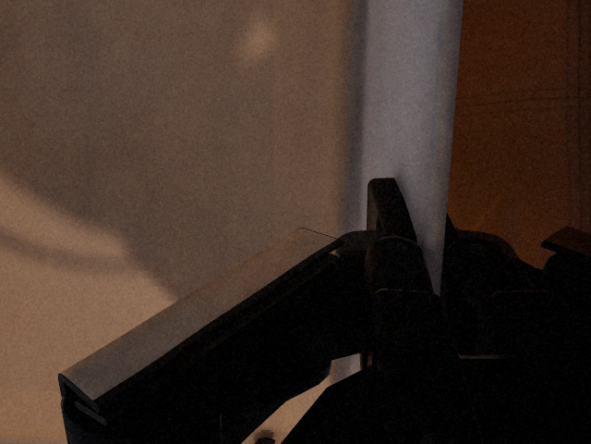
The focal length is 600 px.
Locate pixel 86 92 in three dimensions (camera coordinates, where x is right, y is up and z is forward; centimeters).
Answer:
(-9.8, 6.1, 28.0)

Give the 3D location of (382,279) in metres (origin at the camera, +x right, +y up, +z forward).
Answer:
(0.016, -0.011, 0.115)

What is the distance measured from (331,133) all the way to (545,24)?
0.635 ft

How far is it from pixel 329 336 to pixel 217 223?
179mm

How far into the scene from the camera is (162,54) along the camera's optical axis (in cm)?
27.2

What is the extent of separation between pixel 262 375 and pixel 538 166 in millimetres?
345

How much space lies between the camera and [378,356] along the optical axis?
0.093 meters

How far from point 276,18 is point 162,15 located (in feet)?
0.168

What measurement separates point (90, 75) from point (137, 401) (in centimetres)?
22.6

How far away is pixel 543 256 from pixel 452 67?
1.137ft

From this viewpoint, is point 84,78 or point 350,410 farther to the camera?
point 84,78

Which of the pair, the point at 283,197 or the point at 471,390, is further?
the point at 283,197

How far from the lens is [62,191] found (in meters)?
0.296

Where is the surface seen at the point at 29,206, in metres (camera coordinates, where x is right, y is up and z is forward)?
(-0.134, 0.008, 0.299)

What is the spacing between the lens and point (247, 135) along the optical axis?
28.1 centimetres

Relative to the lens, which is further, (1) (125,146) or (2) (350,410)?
(1) (125,146)

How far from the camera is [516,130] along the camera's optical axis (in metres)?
0.414

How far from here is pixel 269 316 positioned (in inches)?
4.27

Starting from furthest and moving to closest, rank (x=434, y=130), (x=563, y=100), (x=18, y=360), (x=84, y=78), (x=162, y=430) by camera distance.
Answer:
(x=563, y=100), (x=18, y=360), (x=84, y=78), (x=434, y=130), (x=162, y=430)

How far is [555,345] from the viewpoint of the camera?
0.304 feet

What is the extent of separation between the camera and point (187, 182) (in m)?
0.290

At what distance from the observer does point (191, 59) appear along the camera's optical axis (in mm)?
272

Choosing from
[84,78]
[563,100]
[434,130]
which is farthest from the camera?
[563,100]
